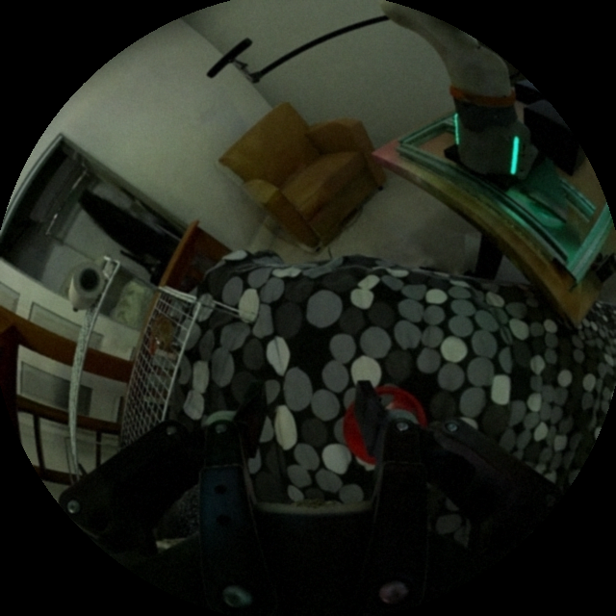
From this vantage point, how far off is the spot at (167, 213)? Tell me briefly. Somewhere near 46.5 in.
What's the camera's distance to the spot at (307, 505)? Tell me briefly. It's roughly 10.1 in from the lens.
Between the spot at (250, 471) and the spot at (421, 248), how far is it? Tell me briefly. Estimated: 52.9 in.
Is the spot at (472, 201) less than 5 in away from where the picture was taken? no
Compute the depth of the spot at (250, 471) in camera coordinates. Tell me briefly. 14.5 in or so.
